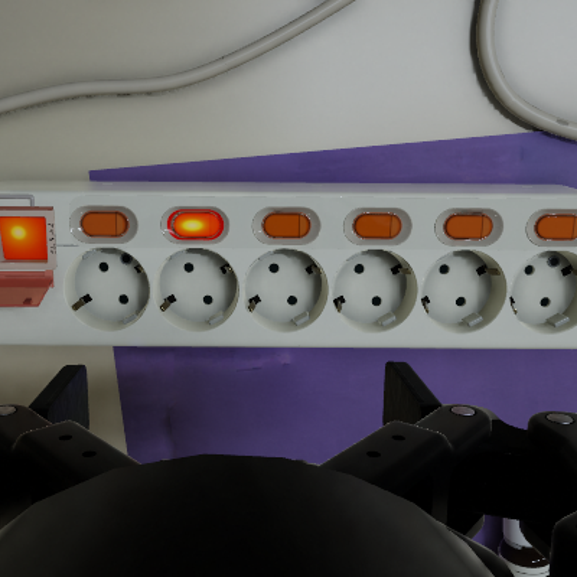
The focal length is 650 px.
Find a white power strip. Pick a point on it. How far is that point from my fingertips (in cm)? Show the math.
Where the fingertips would meet: at (236, 382), depth ≈ 20.1 cm
White power strip: at (283, 232), depth ≈ 29.6 cm
Ahead = object depth - fingertip depth = 29.6 - 20.1 = 9.5 cm
Right of the fingertips ≈ 2.1 cm
Down from the fingertips ≈ -5.5 cm
Straight-line distance = √(ahead² + right² + down²) = √(9.5² + 2.1² + (-5.5)²) = 11.2 cm
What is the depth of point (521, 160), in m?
0.330
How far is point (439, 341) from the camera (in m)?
0.307
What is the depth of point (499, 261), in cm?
30.0
